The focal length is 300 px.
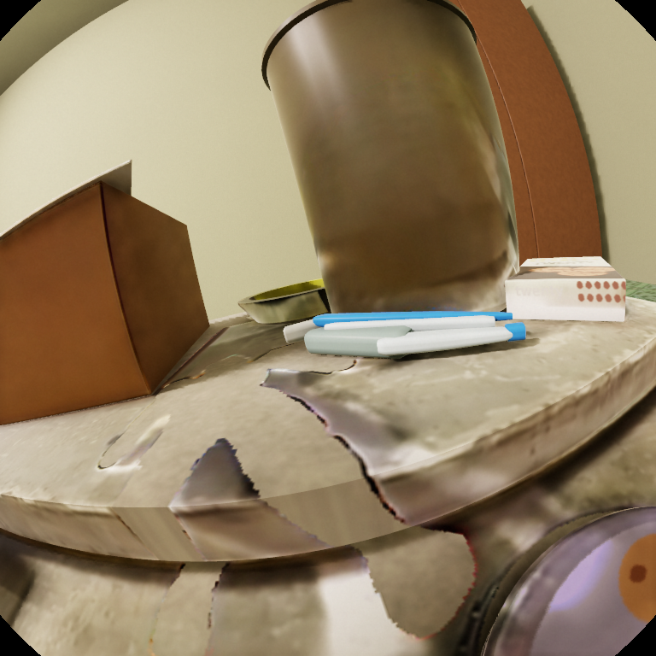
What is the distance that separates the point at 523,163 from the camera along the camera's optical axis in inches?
36.96

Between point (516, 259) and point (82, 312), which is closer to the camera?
point (82, 312)

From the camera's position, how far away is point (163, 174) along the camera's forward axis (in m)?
1.34

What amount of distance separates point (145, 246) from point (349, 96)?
13.6 cm

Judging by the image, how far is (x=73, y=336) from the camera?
10.9 centimetres

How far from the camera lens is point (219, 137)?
1317mm

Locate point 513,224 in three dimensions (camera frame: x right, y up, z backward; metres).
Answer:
(0.096, 0.053, -0.128)

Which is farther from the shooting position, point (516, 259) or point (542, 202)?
point (542, 202)

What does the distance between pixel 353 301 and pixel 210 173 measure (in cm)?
159.0

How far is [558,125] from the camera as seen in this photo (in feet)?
2.90

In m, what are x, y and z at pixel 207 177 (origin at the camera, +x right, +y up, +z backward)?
(-0.636, 0.799, -1.368)

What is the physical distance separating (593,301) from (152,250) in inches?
9.32

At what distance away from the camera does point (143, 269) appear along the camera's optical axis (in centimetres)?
14.4

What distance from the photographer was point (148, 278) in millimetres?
149

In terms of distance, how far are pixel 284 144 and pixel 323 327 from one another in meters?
1.55

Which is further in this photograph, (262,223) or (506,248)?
(262,223)

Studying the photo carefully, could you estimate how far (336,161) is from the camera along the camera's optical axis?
121mm
